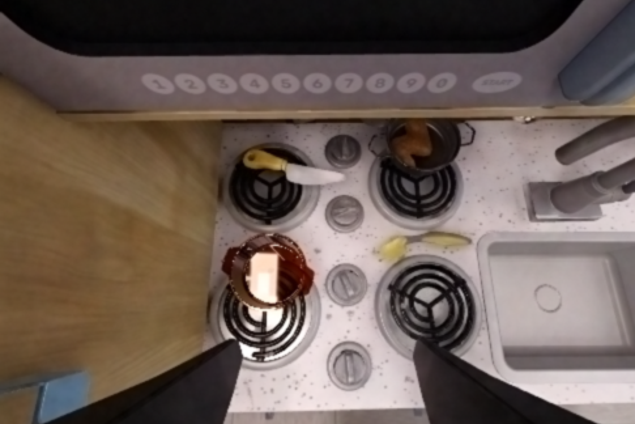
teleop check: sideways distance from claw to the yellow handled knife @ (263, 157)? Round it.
Left by 9cm.

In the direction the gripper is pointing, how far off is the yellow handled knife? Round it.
31cm.

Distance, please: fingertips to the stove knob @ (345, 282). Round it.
25cm.

